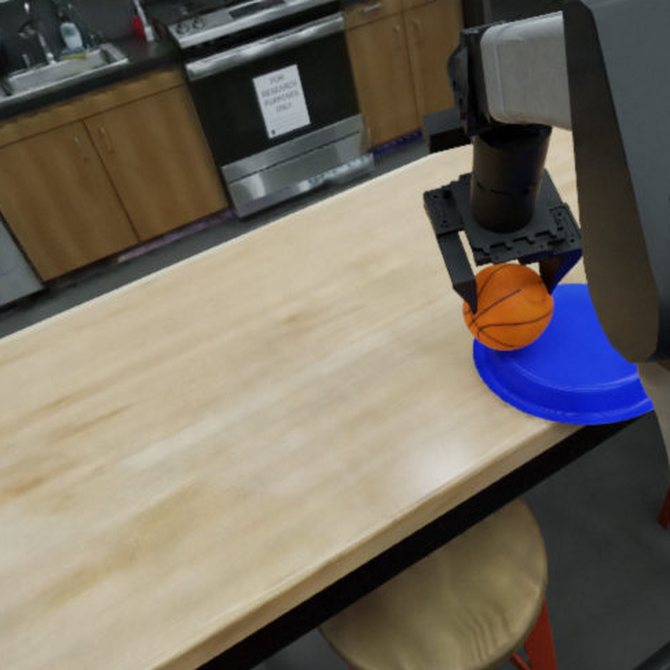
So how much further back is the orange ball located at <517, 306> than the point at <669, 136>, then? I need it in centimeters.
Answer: 40.5 cm
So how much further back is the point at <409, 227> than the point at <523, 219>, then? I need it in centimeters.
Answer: 41.2 cm
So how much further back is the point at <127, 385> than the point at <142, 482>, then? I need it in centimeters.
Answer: 12.5 cm
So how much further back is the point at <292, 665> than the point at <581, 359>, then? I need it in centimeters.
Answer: 87.0 cm
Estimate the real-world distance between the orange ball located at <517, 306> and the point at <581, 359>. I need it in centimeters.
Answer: 10.2 cm
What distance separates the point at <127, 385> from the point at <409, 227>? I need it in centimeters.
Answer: 45.0 cm
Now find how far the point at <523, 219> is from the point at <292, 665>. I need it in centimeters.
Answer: 132.7 cm
